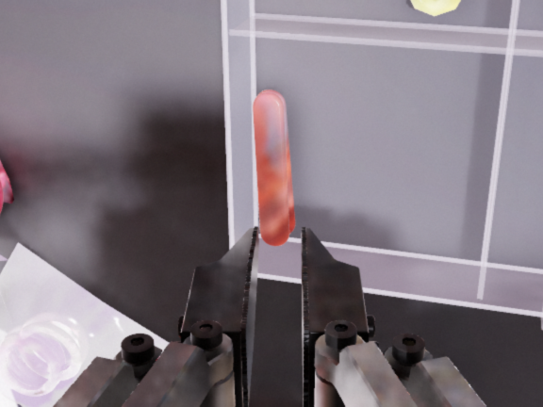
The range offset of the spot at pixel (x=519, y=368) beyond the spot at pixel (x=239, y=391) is 2.8 inches.
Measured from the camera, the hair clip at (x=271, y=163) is 8.8 inches away.
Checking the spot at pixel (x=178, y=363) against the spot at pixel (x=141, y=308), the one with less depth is the spot at pixel (x=178, y=363).
